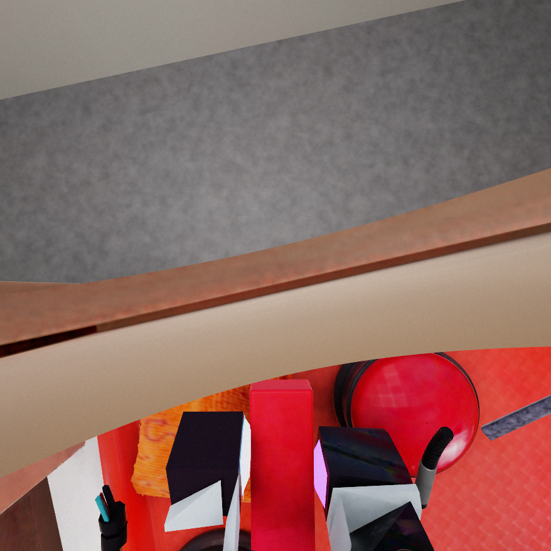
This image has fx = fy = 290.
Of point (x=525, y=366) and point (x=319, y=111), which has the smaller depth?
Point (x=525, y=366).

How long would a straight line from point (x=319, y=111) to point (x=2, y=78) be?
0.970 m.

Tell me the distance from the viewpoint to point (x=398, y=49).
1.002 m.

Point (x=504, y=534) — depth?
0.191 m.

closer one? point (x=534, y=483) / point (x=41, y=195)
Point (x=534, y=483).

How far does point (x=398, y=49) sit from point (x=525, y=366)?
1.163 m.

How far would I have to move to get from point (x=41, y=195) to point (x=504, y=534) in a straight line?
1.245 m.

